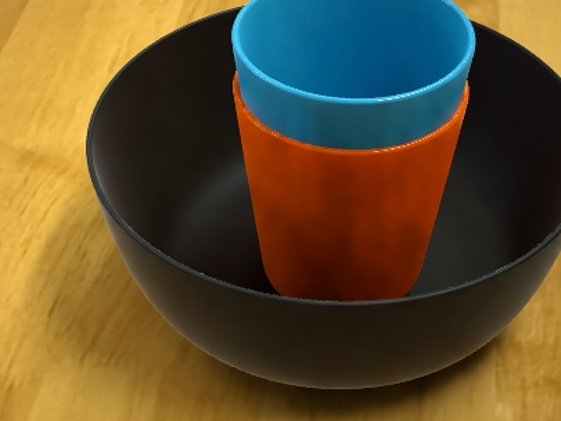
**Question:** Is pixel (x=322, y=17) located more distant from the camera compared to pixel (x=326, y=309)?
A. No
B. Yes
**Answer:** B.

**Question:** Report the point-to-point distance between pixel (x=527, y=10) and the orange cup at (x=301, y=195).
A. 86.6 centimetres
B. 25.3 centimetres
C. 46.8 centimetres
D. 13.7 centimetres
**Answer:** B.

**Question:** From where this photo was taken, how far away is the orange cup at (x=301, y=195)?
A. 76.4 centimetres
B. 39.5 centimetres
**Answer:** B.

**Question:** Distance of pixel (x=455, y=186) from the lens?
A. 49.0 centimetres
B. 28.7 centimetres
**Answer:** A.

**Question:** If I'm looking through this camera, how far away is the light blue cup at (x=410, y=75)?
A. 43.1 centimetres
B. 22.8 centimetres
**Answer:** A.

